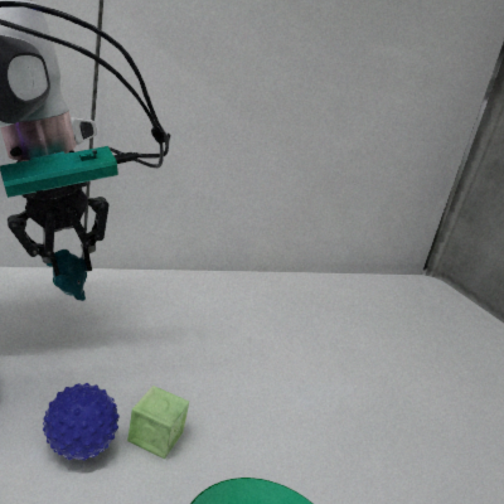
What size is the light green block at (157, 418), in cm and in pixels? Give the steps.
True size ≈ 7.4 cm
Endpoints: (143, 448), (171, 393)
Size in pixels = √((171 - 143)² + (448 - 393)²) = 62 px
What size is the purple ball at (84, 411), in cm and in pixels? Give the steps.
True size ≈ 8.5 cm
Endpoints: (65, 458), (96, 385)
Size in pixels = √((96 - 65)² + (458 - 385)²) = 79 px
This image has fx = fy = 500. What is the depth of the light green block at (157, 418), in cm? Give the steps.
Depth = focal length · true size / size in pixels = 500 · 7.4 / 62 = 59.7 cm
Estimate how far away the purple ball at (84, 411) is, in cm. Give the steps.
Depth = focal length · true size / size in pixels = 500 · 8.5 / 79 = 53.8 cm
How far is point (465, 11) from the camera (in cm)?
100.5
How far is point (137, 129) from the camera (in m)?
0.920
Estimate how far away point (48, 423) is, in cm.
55.5
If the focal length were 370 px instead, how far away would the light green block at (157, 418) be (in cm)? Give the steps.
Depth = focal length · true size / size in pixels = 370 · 7.4 / 62 = 44.2 cm
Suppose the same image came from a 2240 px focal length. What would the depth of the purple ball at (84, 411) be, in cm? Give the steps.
Depth = focal length · true size / size in pixels = 2240 · 8.5 / 79 = 241.0 cm
